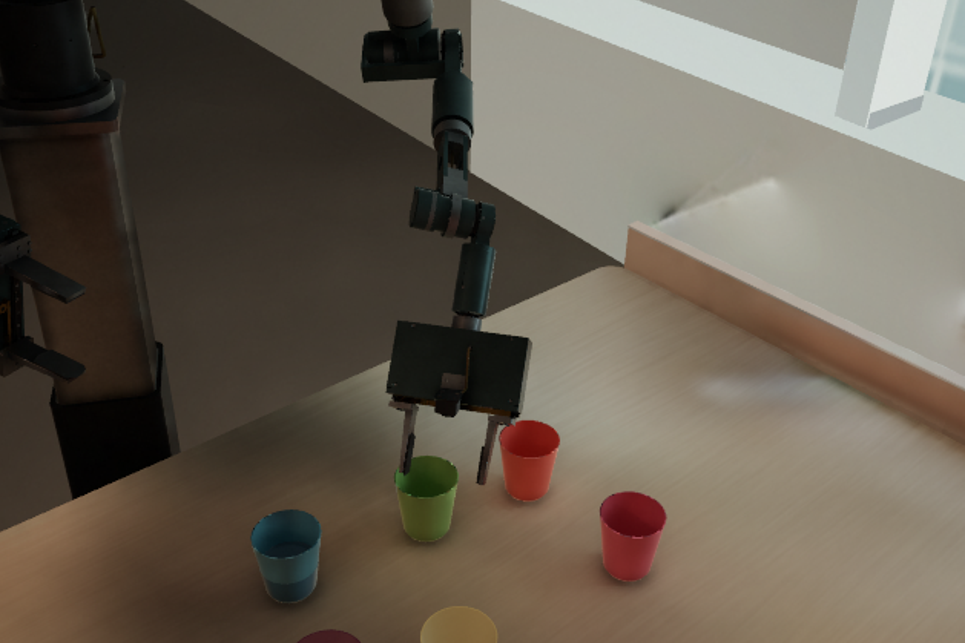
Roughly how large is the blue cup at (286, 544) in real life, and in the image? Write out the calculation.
Real size ≈ 10.2 cm
Opposite edges: (286, 509), (286, 603)
Apparent size = 603 - 509 = 94 px
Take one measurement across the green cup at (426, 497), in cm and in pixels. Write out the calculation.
Real size ≈ 10.2 cm
Opposite edges: (426, 456), (426, 541)
Apparent size = 541 - 456 = 85 px
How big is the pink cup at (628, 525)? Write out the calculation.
Real size ≈ 10.2 cm
Opposite edges: (612, 576), (640, 492)
Apparent size = sqrt((640 - 612)^2 + (576 - 492)^2) = 89 px
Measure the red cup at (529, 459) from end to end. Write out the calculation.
Real size ≈ 10.3 cm
Opposite edges: (529, 420), (529, 501)
Apparent size = 501 - 420 = 81 px
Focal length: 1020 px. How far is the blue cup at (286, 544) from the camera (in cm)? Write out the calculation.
Depth = focal length * real size / apparent size = 1020 * 10.2 / 94 = 110.7 cm
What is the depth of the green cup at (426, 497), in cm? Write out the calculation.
Depth = focal length * real size / apparent size = 1020 * 10.2 / 85 = 122.4 cm
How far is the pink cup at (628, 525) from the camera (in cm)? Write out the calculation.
Depth = focal length * real size / apparent size = 1020 * 10.2 / 89 = 116.9 cm
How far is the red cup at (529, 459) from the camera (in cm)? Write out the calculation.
Depth = focal length * real size / apparent size = 1020 * 10.3 / 81 = 129.7 cm
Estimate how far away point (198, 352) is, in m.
2.880
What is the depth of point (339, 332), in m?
2.991
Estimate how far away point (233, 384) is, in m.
2.754
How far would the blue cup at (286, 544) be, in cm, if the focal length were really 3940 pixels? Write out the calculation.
Depth = focal length * real size / apparent size = 3940 * 10.2 / 94 = 427.5 cm
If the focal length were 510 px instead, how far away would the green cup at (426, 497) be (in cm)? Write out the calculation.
Depth = focal length * real size / apparent size = 510 * 10.2 / 85 = 61.2 cm
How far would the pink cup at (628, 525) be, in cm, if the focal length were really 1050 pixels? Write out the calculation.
Depth = focal length * real size / apparent size = 1050 * 10.2 / 89 = 120.3 cm
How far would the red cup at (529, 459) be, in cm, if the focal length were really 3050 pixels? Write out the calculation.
Depth = focal length * real size / apparent size = 3050 * 10.3 / 81 = 387.8 cm
